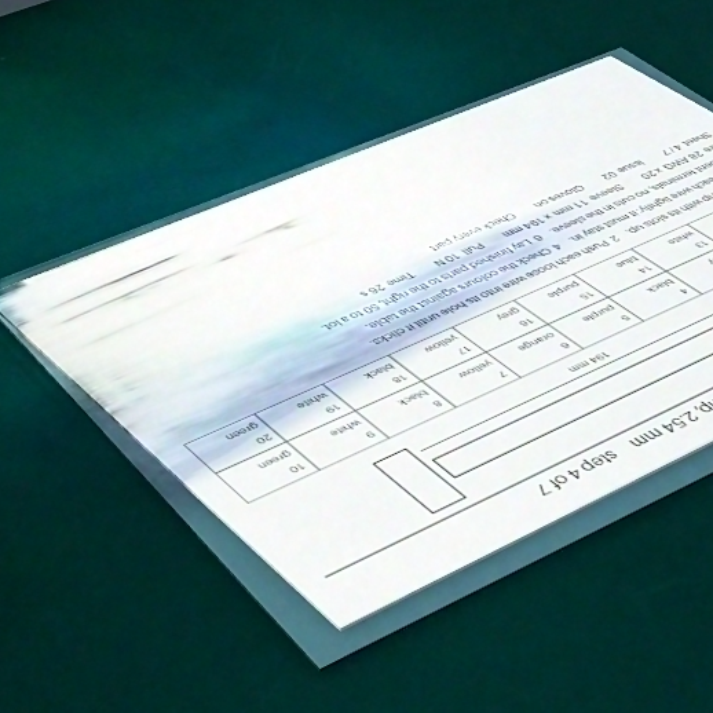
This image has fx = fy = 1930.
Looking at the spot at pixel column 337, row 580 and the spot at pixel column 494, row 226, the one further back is the spot at pixel column 494, row 226.
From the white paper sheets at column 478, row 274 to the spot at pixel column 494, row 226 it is 3cm.
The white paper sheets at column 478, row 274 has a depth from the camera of 71cm.
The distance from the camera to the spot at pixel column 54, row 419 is 66cm.
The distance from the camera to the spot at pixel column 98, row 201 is 76cm.
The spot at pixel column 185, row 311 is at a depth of 70cm.
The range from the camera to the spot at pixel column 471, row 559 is 60cm.
